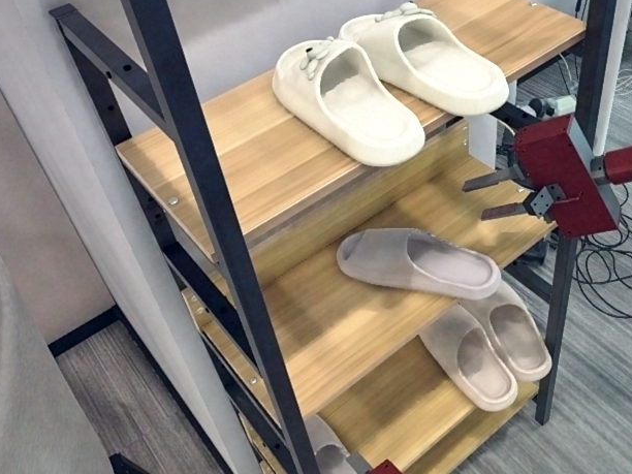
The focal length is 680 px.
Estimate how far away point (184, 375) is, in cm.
130.4
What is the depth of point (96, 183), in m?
0.916
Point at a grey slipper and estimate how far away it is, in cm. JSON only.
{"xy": [449, 265], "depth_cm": 108.0}
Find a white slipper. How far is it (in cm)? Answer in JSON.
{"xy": [388, 131], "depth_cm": 74.9}
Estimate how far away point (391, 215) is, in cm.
120.5
